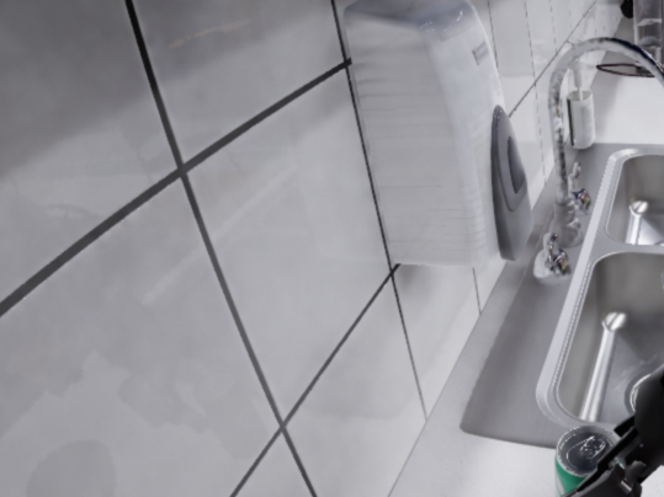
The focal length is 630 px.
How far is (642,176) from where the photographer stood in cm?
117.0

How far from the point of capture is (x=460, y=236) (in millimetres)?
538

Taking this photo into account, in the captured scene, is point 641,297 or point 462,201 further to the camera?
point 641,297

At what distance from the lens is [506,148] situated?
52.8cm

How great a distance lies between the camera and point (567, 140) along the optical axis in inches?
50.31

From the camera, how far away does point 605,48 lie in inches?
27.53

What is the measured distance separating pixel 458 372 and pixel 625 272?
1.149 ft

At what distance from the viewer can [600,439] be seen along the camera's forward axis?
0.468 m

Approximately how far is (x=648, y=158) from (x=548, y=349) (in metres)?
0.645

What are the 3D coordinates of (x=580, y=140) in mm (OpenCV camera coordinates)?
(503, -225, 1201)

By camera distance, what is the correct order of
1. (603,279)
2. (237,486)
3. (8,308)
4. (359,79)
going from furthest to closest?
1. (603,279)
2. (359,79)
3. (237,486)
4. (8,308)

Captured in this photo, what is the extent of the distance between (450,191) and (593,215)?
22.05 inches

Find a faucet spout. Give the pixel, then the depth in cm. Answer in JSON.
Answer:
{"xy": [662, 75], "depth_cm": 64.8}

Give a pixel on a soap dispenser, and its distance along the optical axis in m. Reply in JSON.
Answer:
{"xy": [587, 137], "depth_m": 1.194}

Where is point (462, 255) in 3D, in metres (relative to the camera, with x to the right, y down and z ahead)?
(0.115, 0.006, 0.547)

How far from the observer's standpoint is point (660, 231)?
1.112m

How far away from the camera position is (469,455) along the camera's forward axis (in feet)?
2.044

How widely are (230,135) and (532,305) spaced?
0.556 meters
